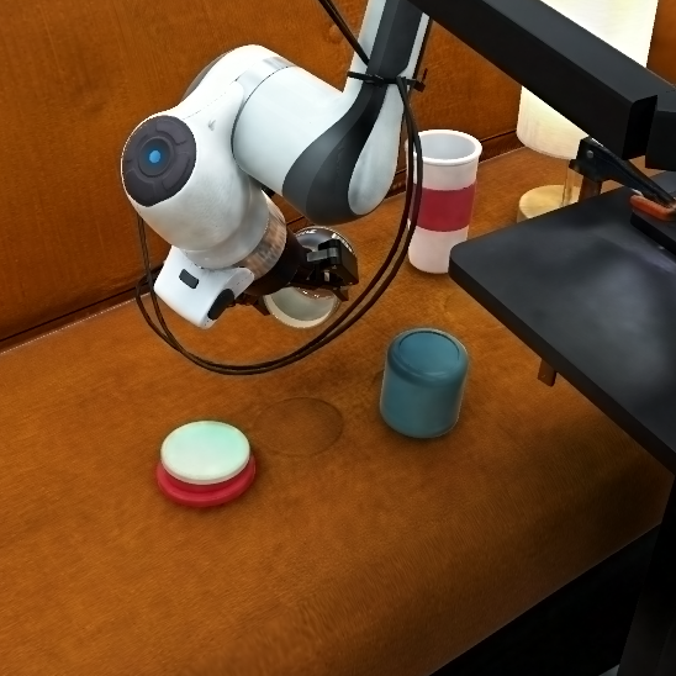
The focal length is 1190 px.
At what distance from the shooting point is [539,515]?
1.20 metres

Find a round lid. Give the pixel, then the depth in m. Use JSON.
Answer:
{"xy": [193, 455], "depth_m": 1.130}

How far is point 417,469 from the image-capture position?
1181mm

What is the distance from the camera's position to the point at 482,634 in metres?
1.22

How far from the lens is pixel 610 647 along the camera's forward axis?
5.130 feet

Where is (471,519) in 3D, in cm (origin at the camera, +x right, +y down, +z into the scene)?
(13.1, 17.8, 115.9)

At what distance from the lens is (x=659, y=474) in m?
1.30

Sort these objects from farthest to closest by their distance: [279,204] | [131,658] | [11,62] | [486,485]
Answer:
[279,204] → [11,62] → [486,485] → [131,658]

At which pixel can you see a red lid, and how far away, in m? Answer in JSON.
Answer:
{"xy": [205, 492], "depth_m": 1.118}

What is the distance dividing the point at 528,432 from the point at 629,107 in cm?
81.6

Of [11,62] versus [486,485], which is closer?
[486,485]

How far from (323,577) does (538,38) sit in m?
0.69

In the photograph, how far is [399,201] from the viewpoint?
63.73 inches

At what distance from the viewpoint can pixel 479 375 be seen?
1286 mm

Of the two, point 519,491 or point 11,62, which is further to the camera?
point 11,62

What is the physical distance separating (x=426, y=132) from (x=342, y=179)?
1.763ft

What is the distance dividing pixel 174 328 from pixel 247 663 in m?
0.46

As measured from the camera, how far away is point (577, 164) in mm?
1011

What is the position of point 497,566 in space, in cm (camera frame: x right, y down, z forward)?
(15.8, 22.6, 117.1)

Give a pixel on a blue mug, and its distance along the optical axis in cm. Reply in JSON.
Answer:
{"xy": [434, 389], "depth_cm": 116.2}
